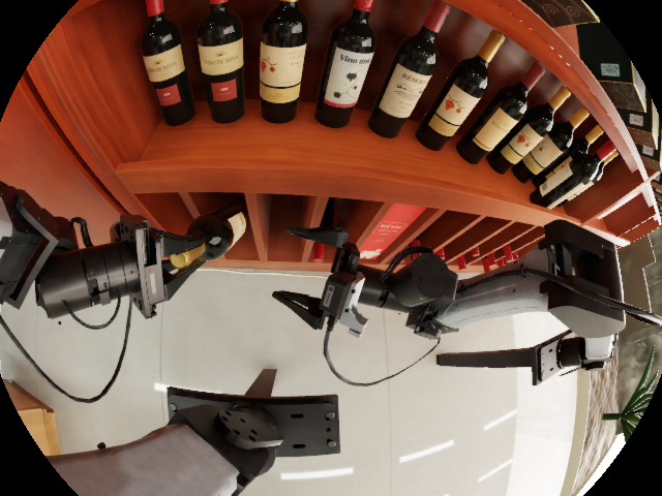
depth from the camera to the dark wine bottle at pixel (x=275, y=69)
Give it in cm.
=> 30.4 cm
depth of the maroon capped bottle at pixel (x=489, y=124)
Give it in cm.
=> 38.4 cm
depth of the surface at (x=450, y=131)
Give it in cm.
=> 41.4 cm
